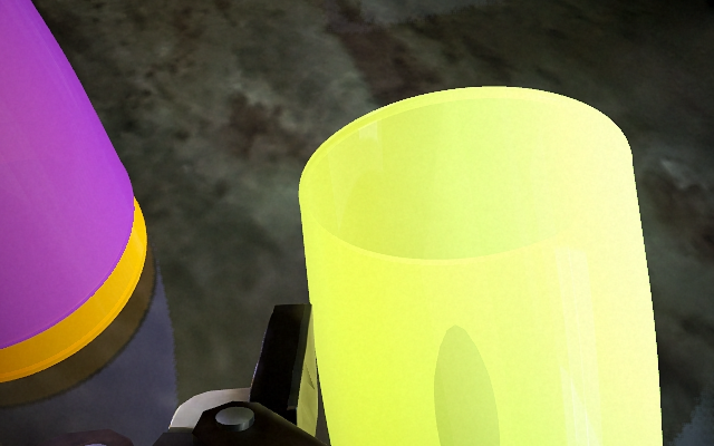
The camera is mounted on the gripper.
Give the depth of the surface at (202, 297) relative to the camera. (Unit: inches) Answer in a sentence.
The camera sees the surface at (202, 297) at a depth of 8.6 inches.

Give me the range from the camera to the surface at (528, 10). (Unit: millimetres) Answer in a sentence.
The camera sees the surface at (528, 10) at a depth of 285 millimetres.

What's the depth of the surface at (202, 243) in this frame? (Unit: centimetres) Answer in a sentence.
The estimated depth of the surface at (202, 243) from the camera is 22.8 centimetres.

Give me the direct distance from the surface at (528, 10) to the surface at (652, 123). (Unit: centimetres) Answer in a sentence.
Measured point to point, the surface at (528, 10) and the surface at (652, 123) are 6.2 centimetres apart.

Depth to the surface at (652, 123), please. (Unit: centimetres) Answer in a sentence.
Looking through the camera, the surface at (652, 123) is about 25.3 centimetres away.

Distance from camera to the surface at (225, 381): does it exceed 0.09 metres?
yes

